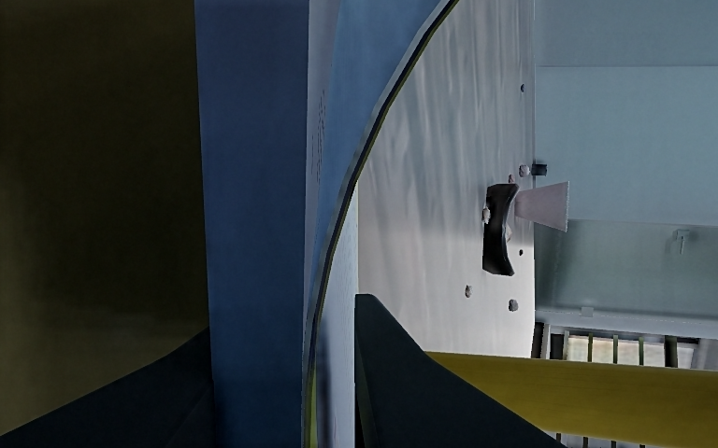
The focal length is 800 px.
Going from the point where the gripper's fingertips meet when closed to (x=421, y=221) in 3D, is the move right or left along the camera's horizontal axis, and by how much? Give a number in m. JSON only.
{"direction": "right", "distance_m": 0.158}

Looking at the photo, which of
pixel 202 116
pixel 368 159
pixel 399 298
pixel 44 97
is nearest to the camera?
pixel 202 116

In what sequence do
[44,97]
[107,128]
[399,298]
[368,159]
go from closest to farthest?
[44,97] → [107,128] → [368,159] → [399,298]

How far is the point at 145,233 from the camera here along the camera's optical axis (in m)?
0.238

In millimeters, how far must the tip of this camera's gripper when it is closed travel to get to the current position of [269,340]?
45

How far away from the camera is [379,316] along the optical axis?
10.5cm

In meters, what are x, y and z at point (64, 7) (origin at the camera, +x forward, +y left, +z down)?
(0.197, 0.072, -0.053)

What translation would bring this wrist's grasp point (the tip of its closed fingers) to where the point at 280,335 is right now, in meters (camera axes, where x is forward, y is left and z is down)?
(-0.045, 0.001, -0.005)

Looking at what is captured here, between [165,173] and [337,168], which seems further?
[165,173]

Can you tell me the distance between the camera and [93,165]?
0.212 m

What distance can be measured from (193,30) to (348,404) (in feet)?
0.484

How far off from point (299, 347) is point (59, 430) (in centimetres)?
2.3

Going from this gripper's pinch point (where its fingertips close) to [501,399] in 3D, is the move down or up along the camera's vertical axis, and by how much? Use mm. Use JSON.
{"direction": "down", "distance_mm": 76}

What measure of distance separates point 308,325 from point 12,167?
129mm

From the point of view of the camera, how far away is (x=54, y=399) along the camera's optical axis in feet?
0.658

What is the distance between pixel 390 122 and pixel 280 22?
5.117 ft

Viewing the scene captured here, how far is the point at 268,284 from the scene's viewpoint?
77 millimetres

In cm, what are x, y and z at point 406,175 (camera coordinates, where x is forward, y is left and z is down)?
(177.5, -10.5, -10.9)

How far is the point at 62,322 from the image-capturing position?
7.95 inches

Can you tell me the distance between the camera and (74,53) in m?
0.201

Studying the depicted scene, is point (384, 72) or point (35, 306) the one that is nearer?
point (384, 72)

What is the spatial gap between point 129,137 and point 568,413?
0.898 feet

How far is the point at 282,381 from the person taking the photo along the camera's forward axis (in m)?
0.080

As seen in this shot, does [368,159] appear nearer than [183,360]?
No

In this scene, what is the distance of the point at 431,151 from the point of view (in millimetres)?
2027

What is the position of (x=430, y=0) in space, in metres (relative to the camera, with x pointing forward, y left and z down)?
(0.073, -0.007, -0.020)

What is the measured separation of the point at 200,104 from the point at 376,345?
3.5 centimetres
